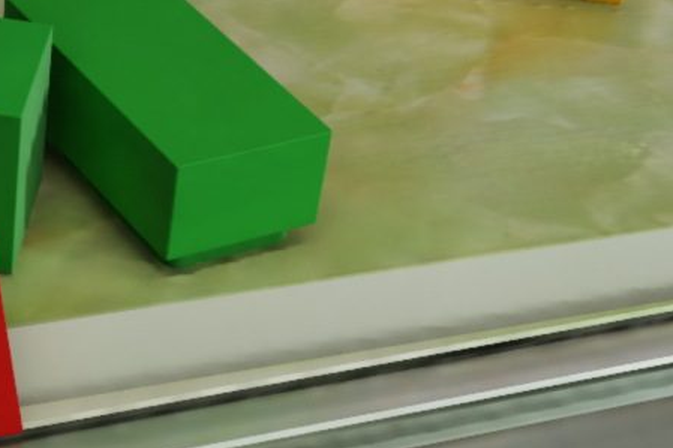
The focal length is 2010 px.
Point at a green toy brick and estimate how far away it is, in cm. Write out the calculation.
Location: (258, 158)
Opposite edges: (84, 180), (232, 41)
Apparent size = √((232 - 84)² + (180 - 41)²) = 203 px
Actual size ≈ 3.8 cm
Depth = focal length × actual size / apparent size = 2010 × 3.8 / 203 = 37.6 cm
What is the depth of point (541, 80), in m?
0.420
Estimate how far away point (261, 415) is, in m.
0.331
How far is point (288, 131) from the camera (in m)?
0.348
